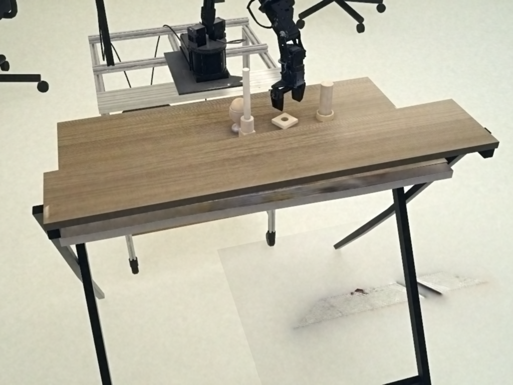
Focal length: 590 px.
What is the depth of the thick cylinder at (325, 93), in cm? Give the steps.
Physical span ≈ 8.2 cm
Edge pixels: (324, 115), (327, 80)
Apparent span = √((327 - 324)² + (115 - 80)²) = 35 px
Depth = focal length · physical span / apparent span = 590 · 8.2 / 35 = 138.2 cm
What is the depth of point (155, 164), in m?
1.02
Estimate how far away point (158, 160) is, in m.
1.03
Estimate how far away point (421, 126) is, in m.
1.11
